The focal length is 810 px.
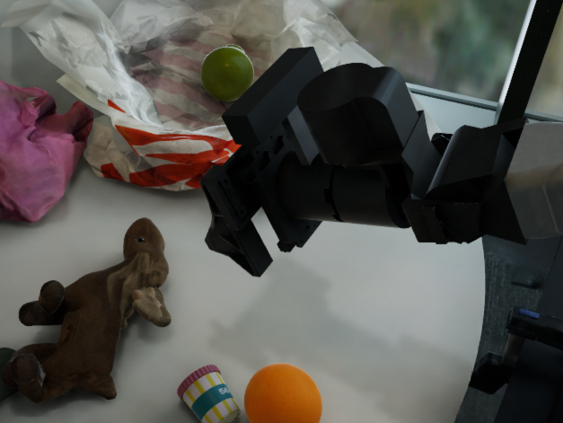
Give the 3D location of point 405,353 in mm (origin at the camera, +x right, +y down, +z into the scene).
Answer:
(124, 141, 809)

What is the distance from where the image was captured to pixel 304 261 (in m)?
0.880

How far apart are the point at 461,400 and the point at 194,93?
507 millimetres

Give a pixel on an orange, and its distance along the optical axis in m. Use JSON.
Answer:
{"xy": [271, 392], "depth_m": 0.699}

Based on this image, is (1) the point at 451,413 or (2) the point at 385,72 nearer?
(2) the point at 385,72

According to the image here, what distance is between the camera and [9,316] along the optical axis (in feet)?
2.694

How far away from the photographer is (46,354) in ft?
2.476

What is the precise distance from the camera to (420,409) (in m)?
0.769

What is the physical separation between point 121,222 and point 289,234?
31.5 centimetres

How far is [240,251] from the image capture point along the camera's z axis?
0.662 m

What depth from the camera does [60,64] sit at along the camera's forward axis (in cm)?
92.5

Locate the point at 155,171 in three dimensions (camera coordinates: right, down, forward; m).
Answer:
(-0.142, -0.046, 0.919)

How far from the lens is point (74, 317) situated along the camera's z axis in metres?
0.757

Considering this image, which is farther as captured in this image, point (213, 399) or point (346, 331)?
point (346, 331)

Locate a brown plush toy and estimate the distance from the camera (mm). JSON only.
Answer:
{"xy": [82, 308], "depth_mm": 760}

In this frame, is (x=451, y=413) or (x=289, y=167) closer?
(x=289, y=167)

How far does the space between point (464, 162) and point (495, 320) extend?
129.5 cm

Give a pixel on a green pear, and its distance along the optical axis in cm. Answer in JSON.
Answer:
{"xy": [221, 74], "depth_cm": 99.2}

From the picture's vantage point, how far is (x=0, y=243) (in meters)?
0.881

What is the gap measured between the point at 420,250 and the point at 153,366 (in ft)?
1.040
